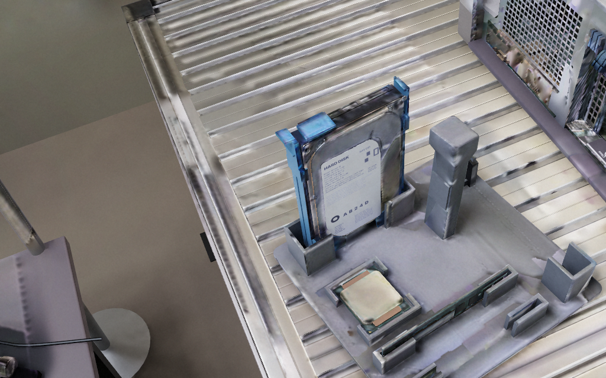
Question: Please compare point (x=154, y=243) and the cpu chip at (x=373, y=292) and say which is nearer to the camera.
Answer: the cpu chip at (x=373, y=292)

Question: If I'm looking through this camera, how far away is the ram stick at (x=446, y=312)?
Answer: 0.563 m

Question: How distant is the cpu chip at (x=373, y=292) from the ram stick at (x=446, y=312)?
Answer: 0.066 m

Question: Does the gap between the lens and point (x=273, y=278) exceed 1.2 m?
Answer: nope

